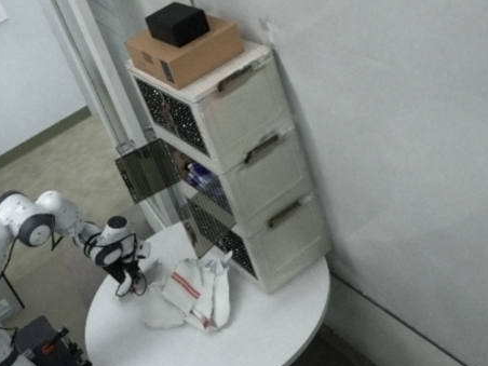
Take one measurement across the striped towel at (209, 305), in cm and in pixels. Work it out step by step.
Physical size: about 20.0 cm
Edges: (201, 329), (221, 274)
Size in the image = sqrt((221 - 201)^2 + (329 - 274)^2) = 59 px
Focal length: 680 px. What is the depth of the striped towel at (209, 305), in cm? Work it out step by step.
Distance = focal length * physical size / size in the image = 680 * 20.0 / 59 = 230.5 cm
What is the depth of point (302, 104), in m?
2.07
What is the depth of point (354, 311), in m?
2.61
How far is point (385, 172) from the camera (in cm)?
187.4
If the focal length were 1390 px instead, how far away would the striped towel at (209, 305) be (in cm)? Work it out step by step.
Distance = focal length * physical size / size in the image = 1390 * 20.0 / 59 = 471.2 cm
